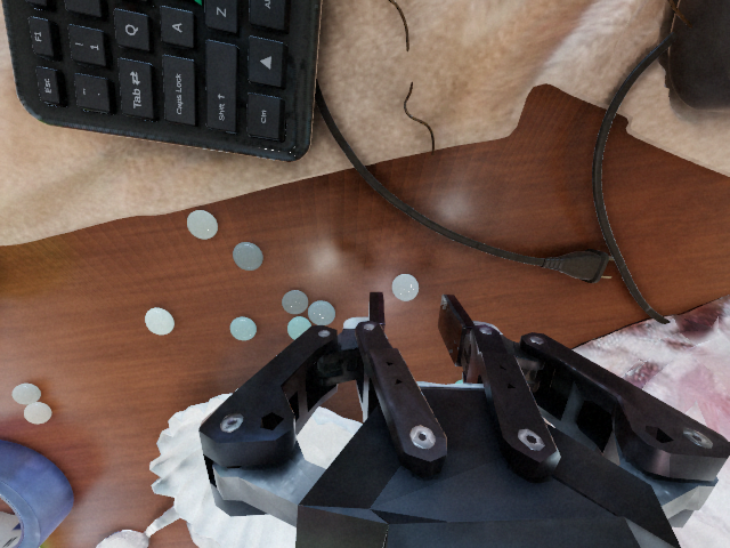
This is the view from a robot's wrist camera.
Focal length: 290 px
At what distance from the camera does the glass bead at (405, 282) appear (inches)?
Approximately 8.1 in.

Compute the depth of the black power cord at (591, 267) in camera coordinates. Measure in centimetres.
Approximately 19.1 cm.

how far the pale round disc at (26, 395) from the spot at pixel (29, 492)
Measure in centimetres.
Approximately 8.6 cm.

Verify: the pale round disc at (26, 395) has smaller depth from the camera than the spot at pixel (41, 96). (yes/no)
No.

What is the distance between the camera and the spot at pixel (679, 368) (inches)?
Approximately 8.1 in.

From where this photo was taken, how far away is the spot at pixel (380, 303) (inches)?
Approximately 5.9 in.

